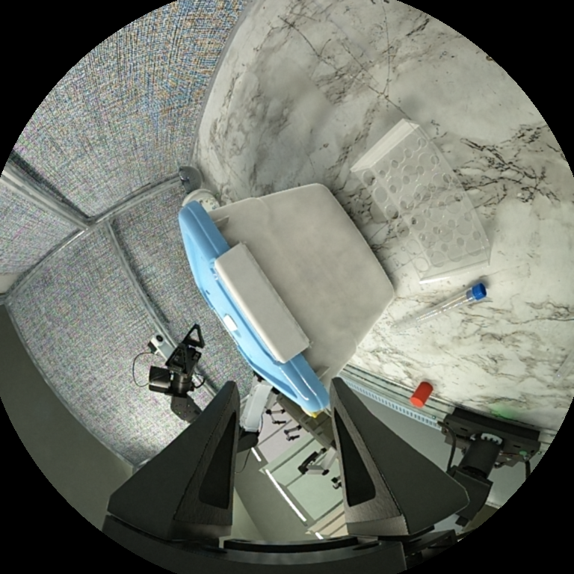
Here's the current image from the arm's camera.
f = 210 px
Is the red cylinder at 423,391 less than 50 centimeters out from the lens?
Yes.

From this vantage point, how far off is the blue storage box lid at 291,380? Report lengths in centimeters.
Estimated at 15.9 centimeters.

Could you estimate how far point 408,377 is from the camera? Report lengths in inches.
It's about 12.4 inches away.

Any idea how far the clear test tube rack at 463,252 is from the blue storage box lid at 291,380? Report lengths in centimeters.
Straight line: 17.8 centimeters.

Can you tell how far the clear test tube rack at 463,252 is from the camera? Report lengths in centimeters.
About 12.9 centimeters from the camera.

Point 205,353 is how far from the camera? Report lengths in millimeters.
It's 847 millimeters away.

